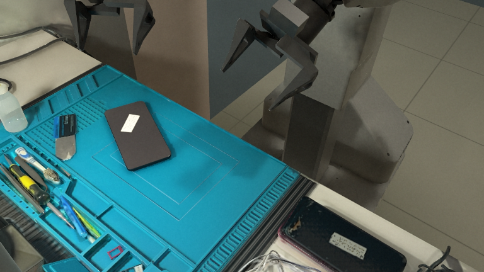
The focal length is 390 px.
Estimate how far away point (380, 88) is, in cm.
128.6
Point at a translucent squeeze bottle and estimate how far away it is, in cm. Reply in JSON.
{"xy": [9, 101], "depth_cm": 64.0}
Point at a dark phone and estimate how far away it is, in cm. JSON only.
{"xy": [140, 128], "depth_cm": 68.8}
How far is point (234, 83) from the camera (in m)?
1.814
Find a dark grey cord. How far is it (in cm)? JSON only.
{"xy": [9, 36], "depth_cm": 86.3}
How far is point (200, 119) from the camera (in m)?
0.723
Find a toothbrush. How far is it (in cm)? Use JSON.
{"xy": [21, 153], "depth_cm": 63.6}
